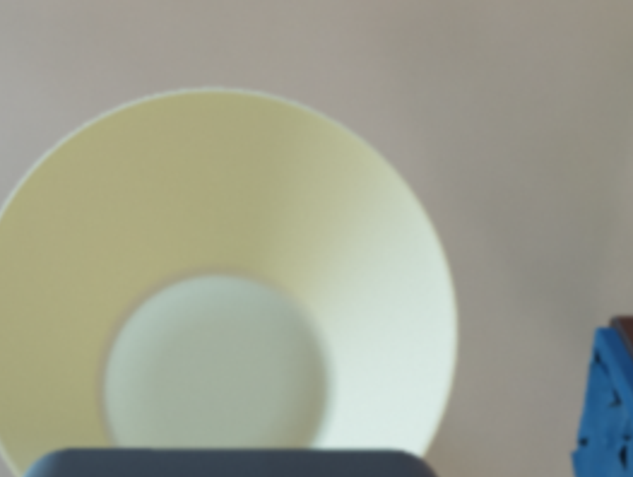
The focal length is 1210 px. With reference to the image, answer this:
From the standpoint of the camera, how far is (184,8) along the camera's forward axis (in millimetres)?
291

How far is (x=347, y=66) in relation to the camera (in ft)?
0.952

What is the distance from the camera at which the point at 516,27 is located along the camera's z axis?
29.6cm

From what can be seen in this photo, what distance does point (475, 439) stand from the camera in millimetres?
271

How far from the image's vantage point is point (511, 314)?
27.8 centimetres
